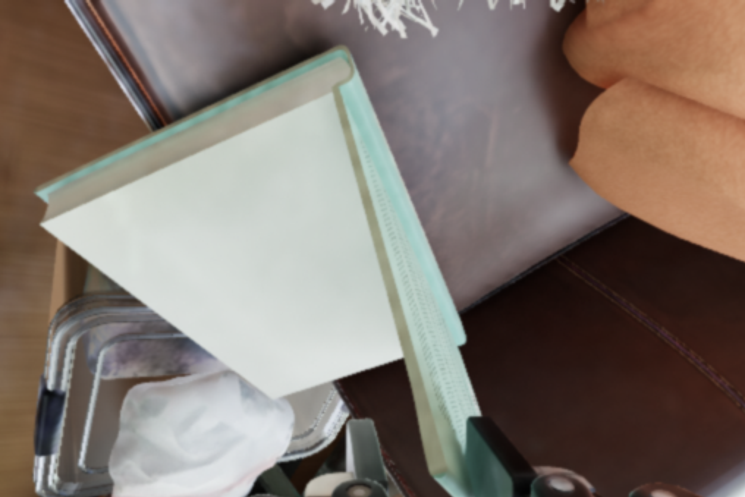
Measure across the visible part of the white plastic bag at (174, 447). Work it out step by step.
Real size ~ 21.6 cm
Edge pixels: (110, 459), (293, 425)
Size in pixels = sqrt((293 - 110)**2 + (459 - 425)**2) = 186 px
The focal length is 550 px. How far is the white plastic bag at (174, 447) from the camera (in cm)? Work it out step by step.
Depth = focal length * real size / size in pixels = 550 * 21.6 / 186 = 63.9 cm
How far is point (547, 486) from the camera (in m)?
0.116
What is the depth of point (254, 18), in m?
0.216
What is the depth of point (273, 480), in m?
1.081
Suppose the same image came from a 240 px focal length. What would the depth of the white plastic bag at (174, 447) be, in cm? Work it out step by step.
Depth = focal length * real size / size in pixels = 240 * 21.6 / 186 = 27.9 cm
